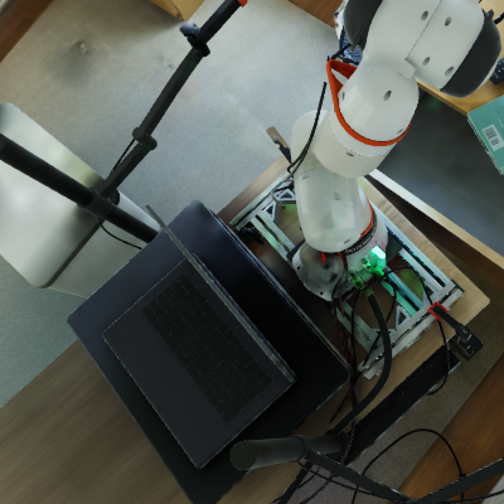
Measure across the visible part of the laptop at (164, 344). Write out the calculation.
True size: about 25.6 cm
Edges: (129, 374), (227, 292)
Size in the image = sqrt((227 - 129)^2 + (374 - 292)^2) = 128 px
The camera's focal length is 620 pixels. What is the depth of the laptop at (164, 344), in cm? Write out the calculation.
Depth = focal length * true size / size in the image = 620 * 25.6 / 128 = 124.0 cm
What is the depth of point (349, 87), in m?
0.828
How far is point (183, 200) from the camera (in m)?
2.411
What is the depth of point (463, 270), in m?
2.107
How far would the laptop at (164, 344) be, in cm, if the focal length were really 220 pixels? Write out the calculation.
Depth = focal length * true size / size in the image = 220 * 25.6 / 128 = 44.0 cm
